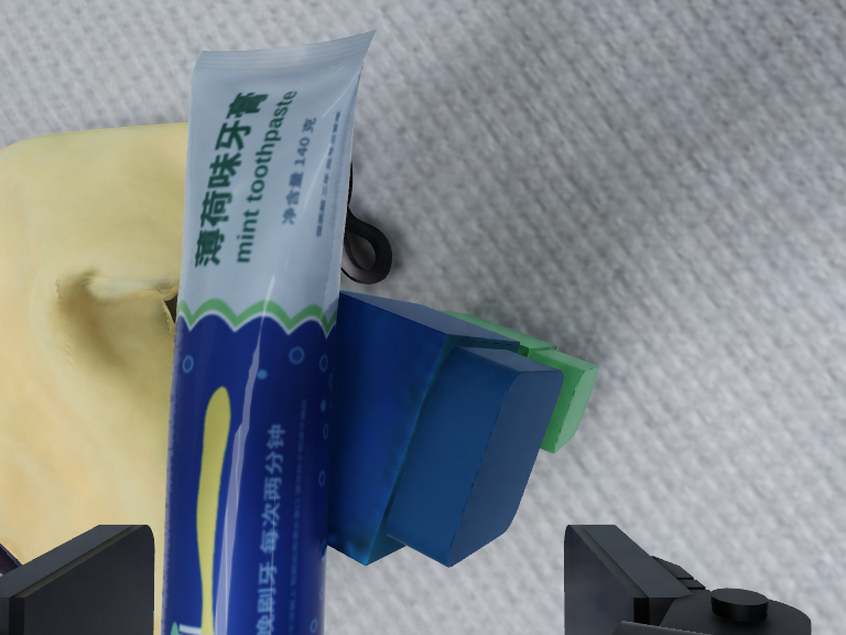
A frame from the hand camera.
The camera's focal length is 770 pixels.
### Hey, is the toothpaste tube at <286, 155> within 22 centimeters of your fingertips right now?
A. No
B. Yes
B. Yes

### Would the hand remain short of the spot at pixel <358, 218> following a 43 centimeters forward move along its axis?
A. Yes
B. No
B. No

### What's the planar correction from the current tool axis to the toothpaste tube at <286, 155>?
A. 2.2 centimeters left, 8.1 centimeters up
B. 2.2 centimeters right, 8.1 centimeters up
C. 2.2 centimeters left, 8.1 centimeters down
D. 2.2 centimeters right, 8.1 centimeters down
A. 2.2 centimeters left, 8.1 centimeters up

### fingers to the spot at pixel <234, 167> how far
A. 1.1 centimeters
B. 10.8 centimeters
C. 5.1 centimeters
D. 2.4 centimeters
B. 10.8 centimeters

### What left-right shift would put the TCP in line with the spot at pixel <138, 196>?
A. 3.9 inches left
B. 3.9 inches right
A. 3.9 inches left

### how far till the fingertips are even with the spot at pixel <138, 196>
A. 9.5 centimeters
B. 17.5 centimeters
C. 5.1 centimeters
B. 17.5 centimeters

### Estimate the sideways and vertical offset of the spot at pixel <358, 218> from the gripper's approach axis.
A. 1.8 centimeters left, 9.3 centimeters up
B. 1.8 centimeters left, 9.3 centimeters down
A. 1.8 centimeters left, 9.3 centimeters up

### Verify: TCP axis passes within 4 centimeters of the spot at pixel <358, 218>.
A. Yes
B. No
B. No

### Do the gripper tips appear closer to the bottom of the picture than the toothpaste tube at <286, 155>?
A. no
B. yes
B. yes

